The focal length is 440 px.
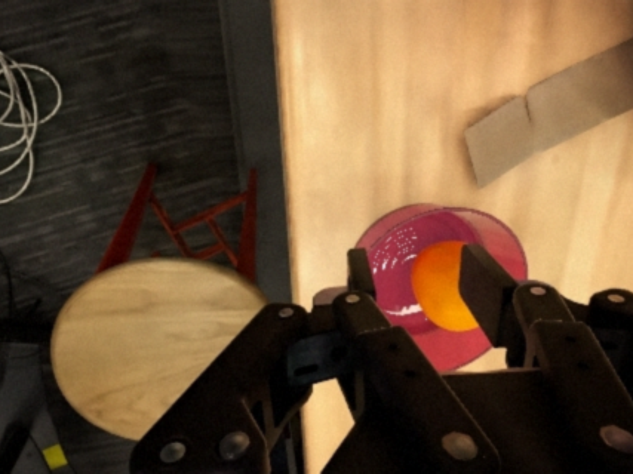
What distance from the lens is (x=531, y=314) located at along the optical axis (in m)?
0.11

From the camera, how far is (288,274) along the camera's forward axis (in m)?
1.44

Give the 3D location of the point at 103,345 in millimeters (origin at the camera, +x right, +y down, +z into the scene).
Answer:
(-310, 158, 647)

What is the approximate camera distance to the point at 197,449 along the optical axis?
0.08 metres

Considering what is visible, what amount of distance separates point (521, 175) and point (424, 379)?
0.26 m

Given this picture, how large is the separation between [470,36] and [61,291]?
1403 mm

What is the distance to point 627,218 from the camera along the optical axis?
0.33 meters

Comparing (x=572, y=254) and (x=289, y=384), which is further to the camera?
(x=572, y=254)

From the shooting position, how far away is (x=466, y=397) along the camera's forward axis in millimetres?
88

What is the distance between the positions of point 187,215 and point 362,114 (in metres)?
1.12

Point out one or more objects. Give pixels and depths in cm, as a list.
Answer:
- cardboard strip [568, 107]: 28.5 cm
- stool [137, 308]: 63.1 cm

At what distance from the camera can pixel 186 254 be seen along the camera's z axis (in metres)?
1.15

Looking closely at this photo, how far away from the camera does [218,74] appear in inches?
46.12

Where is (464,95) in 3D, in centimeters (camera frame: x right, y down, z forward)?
(9.3, -8.8, 27.2)

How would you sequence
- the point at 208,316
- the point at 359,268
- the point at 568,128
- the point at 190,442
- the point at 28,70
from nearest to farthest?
the point at 190,442 → the point at 359,268 → the point at 568,128 → the point at 208,316 → the point at 28,70

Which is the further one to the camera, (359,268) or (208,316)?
(208,316)

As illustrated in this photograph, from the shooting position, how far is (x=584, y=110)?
28.7cm
